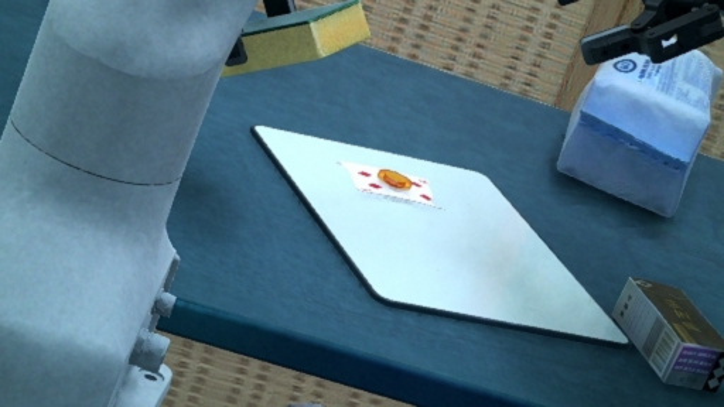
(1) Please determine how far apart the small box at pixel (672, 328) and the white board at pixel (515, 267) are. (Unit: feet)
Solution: roughly 0.5 feet
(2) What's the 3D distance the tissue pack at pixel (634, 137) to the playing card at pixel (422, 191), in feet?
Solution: roughly 0.8 feet
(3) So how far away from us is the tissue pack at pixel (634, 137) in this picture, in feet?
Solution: roughly 8.0 feet
